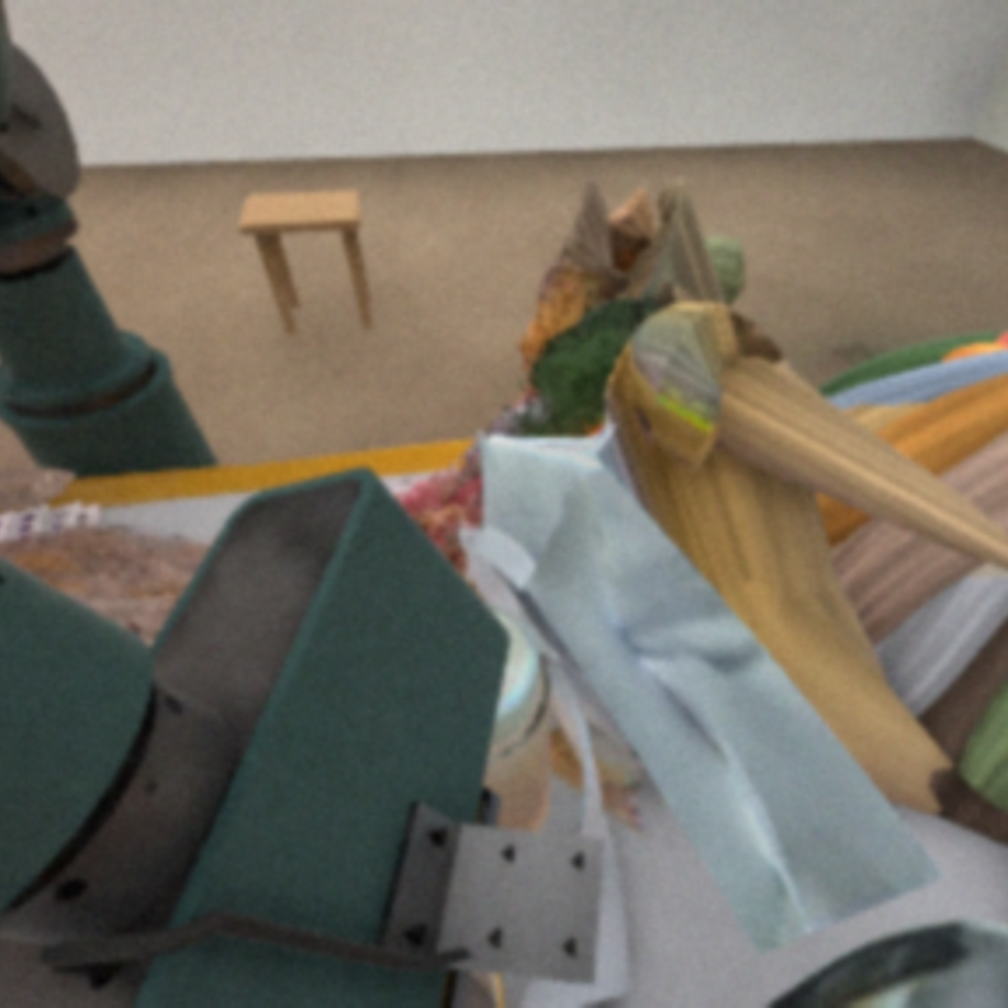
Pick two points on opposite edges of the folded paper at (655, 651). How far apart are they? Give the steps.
True size: about 22.3 cm
Opposite edges: (497, 441), (853, 916)
Apparent size = sqrt((853 - 497)^2 + (916 - 441)^2) = 594 px
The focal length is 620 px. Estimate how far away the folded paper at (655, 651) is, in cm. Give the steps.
Depth = focal length * true size / apparent size = 620 * 22.3 / 594 = 23.3 cm
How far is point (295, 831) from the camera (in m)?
0.108
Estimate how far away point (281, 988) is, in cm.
10.1
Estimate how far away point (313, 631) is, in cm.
11.9
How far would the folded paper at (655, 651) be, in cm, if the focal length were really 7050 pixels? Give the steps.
Depth = focal length * true size / apparent size = 7050 * 22.3 / 594 = 264.7 cm
